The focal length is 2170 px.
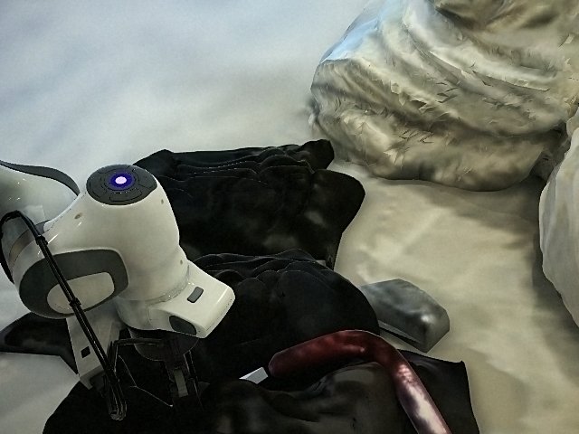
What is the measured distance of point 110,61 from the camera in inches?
125.79

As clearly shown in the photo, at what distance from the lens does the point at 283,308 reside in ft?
8.582

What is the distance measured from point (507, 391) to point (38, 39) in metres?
1.018

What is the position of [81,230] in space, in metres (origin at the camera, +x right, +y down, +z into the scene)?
(-0.211, 0.013, 2.208)

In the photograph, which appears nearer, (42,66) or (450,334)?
(450,334)

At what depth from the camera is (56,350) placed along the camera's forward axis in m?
2.682

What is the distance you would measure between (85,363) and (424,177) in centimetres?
79.9

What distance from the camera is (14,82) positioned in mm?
3157

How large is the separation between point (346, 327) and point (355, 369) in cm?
13.7

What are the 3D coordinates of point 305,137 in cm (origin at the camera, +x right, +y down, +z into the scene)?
(2.2, -11.1, 303.2)

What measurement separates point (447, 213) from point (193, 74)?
489mm

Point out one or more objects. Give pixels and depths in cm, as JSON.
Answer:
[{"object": "red curved tube", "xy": [427, 420], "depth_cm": 247.6}]

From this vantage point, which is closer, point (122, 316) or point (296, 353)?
point (122, 316)

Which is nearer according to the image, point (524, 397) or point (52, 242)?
point (52, 242)

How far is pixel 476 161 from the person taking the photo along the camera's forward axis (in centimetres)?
289.9

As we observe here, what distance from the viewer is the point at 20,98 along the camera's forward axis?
312.6cm

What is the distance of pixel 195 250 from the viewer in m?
2.815

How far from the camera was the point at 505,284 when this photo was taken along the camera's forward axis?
2.774 m
